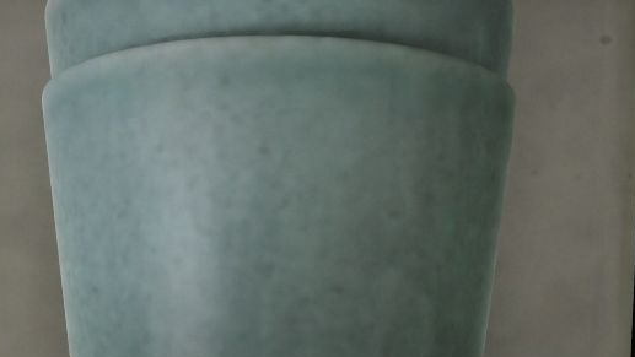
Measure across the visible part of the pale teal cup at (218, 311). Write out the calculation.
Real span: about 7.1 cm
Edges: (65, 311), (488, 311)
Span in the image = 488 - 65 = 423 px
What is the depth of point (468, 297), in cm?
14.0
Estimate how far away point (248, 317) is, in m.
0.13
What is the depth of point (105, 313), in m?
0.14
